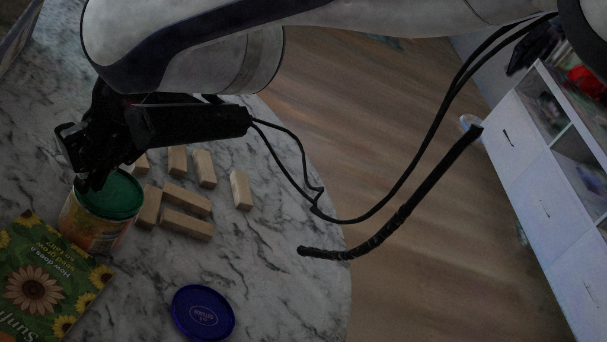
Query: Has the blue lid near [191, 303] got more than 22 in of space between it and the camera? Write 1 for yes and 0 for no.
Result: 1
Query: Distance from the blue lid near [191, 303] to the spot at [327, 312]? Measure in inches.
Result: 8.8 in.
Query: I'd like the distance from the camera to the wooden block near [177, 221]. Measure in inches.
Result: 36.7 in.
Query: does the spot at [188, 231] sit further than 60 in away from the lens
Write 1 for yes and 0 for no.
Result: 0
